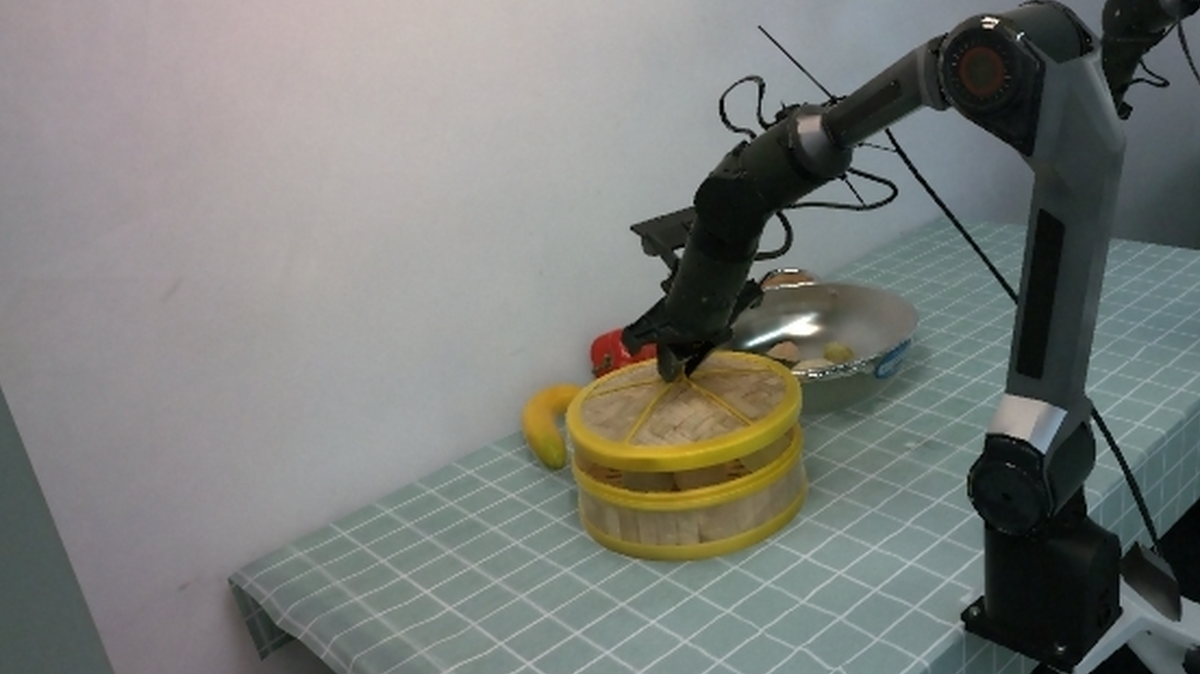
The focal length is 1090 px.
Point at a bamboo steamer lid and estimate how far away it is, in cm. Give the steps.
Position in the image: (620, 409)
Endpoints: (565, 425), (801, 401)
Size in pixels = √((801 − 565)² + (425 − 401)²) = 237 px
Real size ≈ 21.7 cm
Depth = focal length × real size / size in pixels = 1090 × 21.7 / 237 = 99.8 cm
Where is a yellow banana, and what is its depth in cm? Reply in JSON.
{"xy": [555, 403], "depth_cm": 123.7}
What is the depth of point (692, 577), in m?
0.94
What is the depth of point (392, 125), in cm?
107.1
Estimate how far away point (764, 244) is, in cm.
152.0
